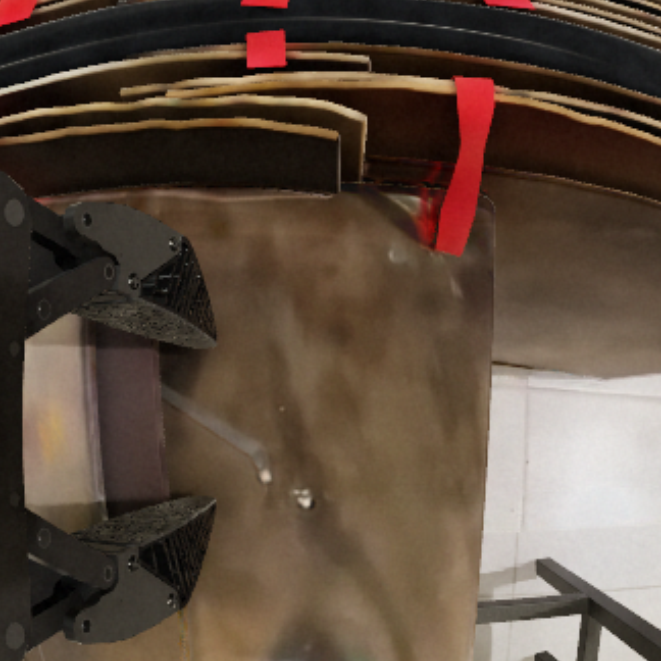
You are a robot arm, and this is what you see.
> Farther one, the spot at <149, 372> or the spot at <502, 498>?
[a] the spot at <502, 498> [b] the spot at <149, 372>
[a]
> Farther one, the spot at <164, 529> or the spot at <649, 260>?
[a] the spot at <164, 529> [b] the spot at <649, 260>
[b]
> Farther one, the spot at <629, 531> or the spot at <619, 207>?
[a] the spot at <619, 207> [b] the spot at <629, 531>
[b]
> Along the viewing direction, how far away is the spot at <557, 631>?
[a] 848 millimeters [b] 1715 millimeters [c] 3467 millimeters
[a]
